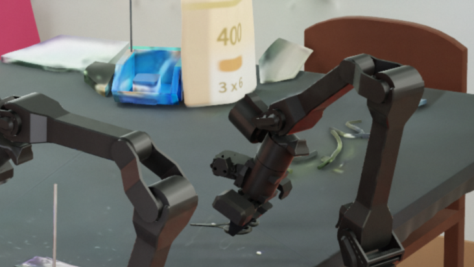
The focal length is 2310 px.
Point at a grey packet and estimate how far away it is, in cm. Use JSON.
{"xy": [283, 67], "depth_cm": 497.8}
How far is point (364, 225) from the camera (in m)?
3.610
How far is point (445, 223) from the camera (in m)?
4.979
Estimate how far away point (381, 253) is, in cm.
364.4
